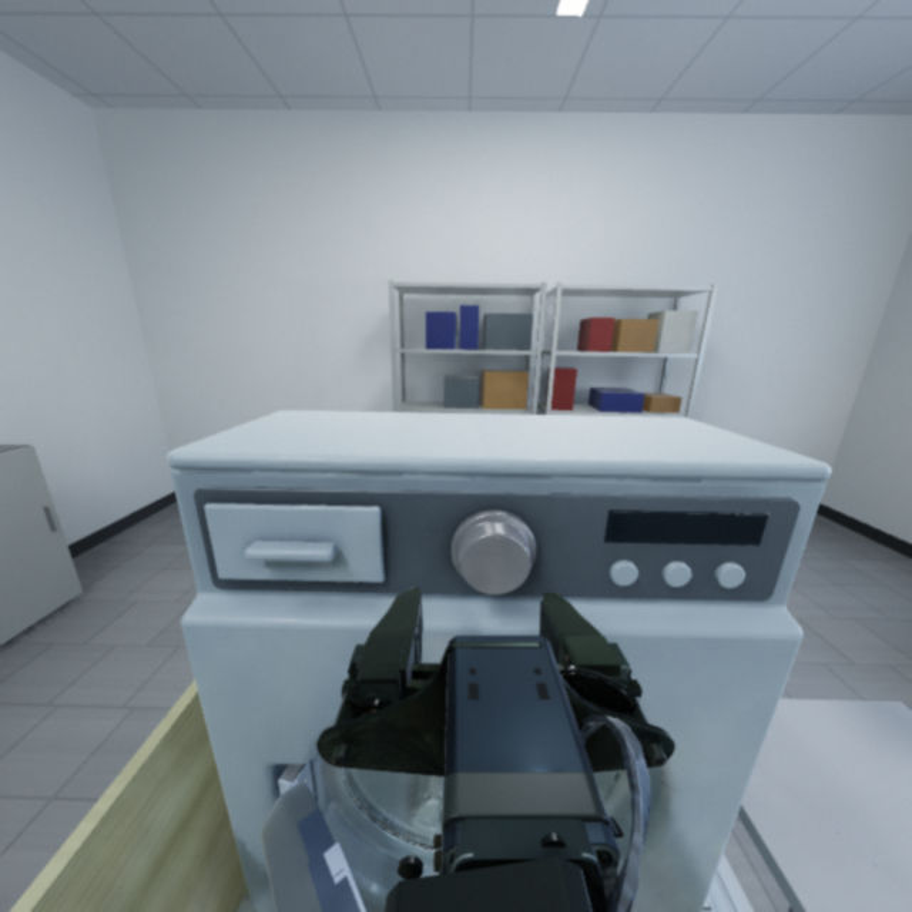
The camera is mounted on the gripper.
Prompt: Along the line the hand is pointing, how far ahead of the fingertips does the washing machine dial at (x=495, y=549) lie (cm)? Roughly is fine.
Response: 3 cm

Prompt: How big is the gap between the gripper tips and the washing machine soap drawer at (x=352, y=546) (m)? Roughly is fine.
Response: 0.08 m

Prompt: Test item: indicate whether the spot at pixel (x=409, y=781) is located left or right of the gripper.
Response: left

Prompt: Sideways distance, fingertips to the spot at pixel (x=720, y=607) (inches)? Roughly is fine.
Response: right by 6 in

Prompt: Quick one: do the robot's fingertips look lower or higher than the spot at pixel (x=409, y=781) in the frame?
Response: higher

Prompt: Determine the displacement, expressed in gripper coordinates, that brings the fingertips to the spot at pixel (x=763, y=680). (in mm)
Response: right by 178 mm; down by 81 mm; forward by 36 mm

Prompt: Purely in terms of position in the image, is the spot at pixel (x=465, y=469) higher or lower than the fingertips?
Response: higher

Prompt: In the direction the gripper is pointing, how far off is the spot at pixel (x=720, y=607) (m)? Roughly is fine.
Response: 0.05 m

